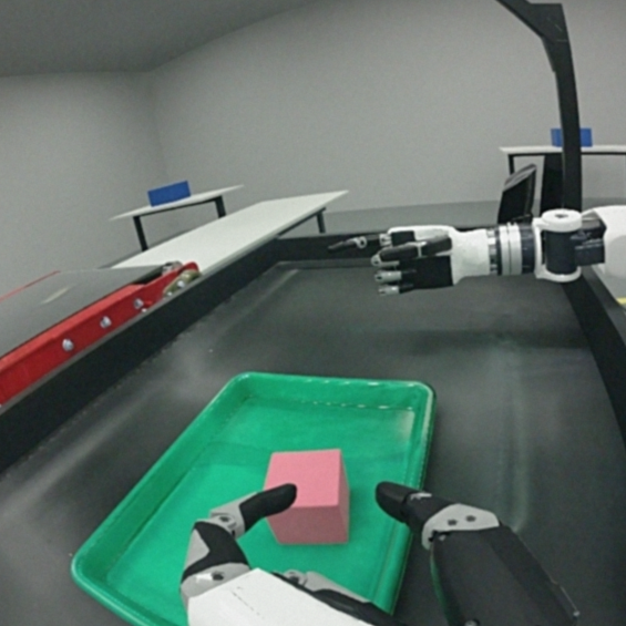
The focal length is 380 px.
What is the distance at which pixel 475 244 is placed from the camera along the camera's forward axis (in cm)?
40.2

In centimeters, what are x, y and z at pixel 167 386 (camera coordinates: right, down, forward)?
(-22.5, 11.6, 55.1)

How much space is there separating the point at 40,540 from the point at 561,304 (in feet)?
2.62

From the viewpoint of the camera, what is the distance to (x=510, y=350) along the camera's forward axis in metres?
0.47

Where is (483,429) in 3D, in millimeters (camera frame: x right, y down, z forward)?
(177, 124, 356)

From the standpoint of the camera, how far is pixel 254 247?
0.96m

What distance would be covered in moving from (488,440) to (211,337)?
51.2 centimetres

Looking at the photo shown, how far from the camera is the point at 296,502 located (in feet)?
0.83

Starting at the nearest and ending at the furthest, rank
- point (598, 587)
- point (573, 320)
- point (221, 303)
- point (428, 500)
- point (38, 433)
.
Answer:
point (428, 500) → point (598, 587) → point (38, 433) → point (573, 320) → point (221, 303)

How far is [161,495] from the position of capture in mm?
337

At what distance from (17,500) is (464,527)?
507 mm

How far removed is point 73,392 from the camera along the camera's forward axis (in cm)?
49.2

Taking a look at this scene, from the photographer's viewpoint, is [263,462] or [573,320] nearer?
[263,462]

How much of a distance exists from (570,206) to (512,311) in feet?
1.02

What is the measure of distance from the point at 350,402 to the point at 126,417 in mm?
319

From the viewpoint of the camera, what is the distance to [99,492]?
0.35 meters

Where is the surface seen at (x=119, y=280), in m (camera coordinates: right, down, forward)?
(-0.433, -0.065, 0.765)

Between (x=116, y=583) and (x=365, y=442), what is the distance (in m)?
0.28

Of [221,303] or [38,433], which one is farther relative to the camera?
[221,303]

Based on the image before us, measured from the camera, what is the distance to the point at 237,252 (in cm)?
135.9

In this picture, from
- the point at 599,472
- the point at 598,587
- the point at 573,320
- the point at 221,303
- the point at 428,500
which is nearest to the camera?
the point at 428,500

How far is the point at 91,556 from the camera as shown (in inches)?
9.79

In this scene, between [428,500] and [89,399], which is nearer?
[428,500]
